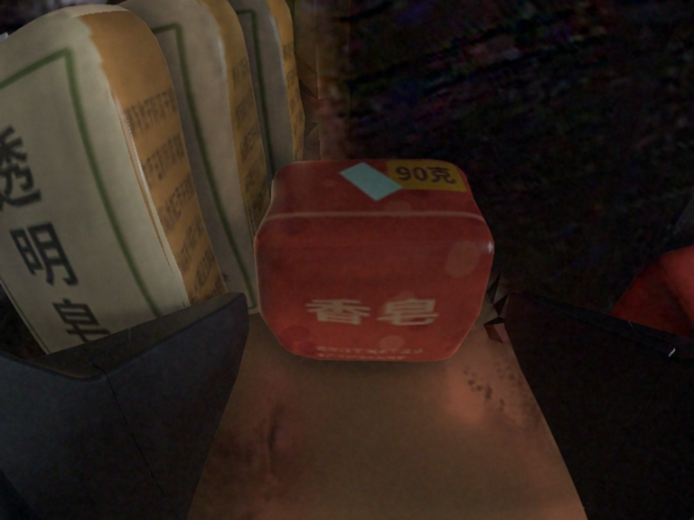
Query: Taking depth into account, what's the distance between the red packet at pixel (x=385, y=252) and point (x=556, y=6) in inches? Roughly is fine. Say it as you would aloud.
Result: four inches
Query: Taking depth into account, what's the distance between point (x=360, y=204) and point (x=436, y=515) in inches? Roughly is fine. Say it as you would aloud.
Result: four inches
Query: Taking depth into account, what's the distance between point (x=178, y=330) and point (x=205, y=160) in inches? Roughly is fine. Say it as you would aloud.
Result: two inches
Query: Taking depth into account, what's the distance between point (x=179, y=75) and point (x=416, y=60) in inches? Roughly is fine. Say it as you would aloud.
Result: three inches
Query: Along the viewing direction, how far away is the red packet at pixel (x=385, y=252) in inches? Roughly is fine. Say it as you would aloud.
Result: three inches
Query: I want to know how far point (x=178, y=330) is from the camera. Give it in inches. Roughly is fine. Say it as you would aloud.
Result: two inches
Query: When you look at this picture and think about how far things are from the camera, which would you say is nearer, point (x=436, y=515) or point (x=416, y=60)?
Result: point (x=436, y=515)
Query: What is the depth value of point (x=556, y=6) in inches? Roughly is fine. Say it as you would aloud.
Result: three inches
